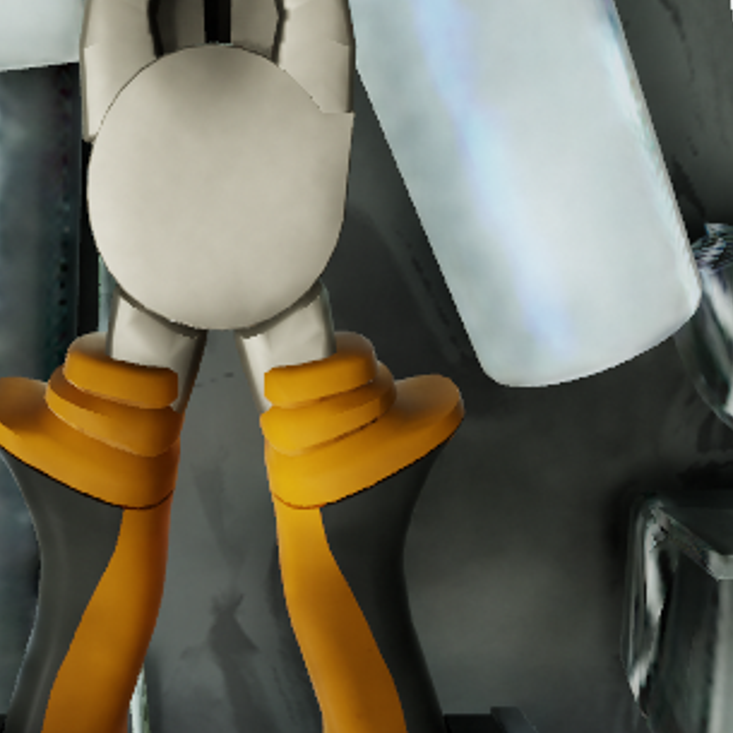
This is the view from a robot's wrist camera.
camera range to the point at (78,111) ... 15 cm.
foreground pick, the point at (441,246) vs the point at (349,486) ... The point at (349,486).
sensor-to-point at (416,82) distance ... 13 cm.
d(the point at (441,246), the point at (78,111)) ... 7 cm.
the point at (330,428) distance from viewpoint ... 10 cm.
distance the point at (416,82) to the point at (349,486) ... 7 cm.
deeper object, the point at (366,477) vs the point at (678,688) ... The point at (678,688).
